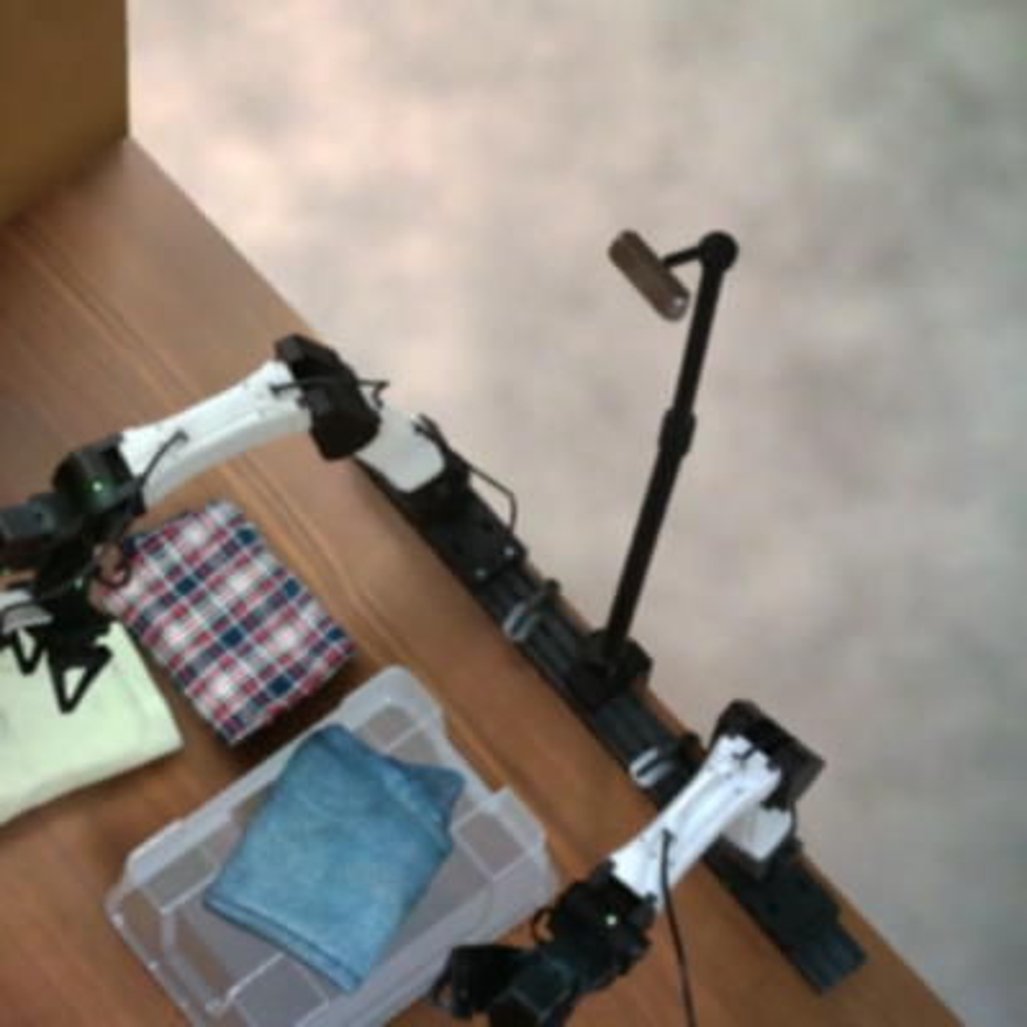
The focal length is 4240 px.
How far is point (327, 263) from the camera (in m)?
5.43
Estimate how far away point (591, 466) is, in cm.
531.2
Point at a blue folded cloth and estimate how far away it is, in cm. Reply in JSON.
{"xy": [350, 889], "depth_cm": 411.0}
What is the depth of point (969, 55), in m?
5.57
